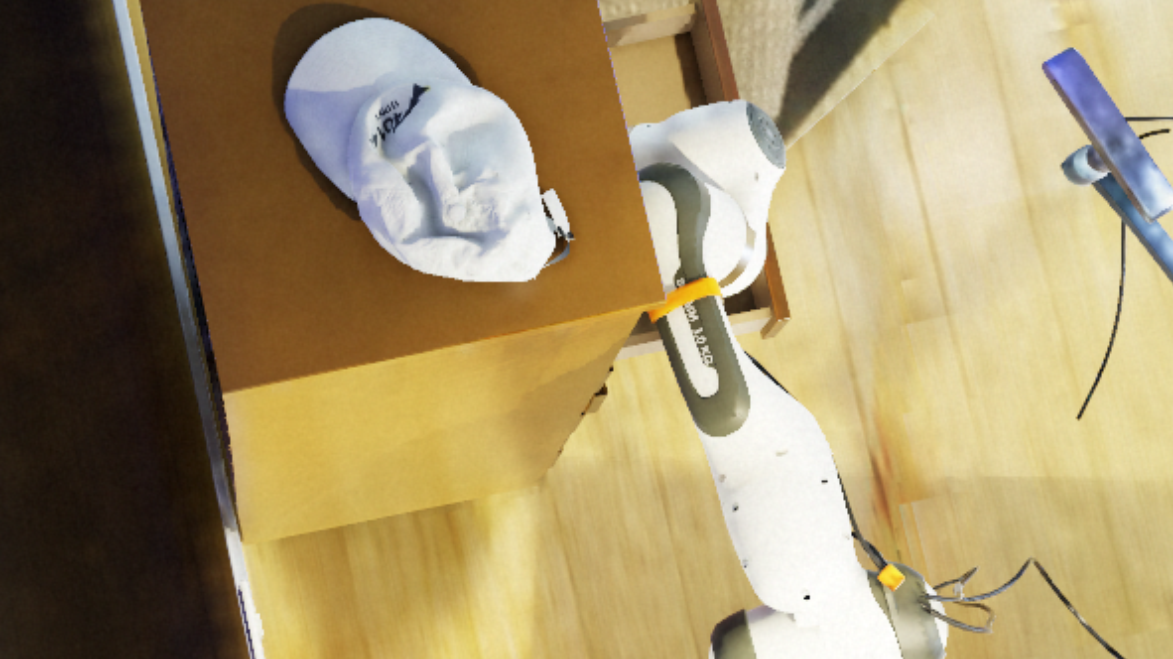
- What is the longest measurement of the white hat?
- ~29 cm
- Compared to 8 cm, is the white hat wider?
- yes
- Which one is more distant from the lens: the white hat or the wooden cabinet at 417,415?
- the wooden cabinet
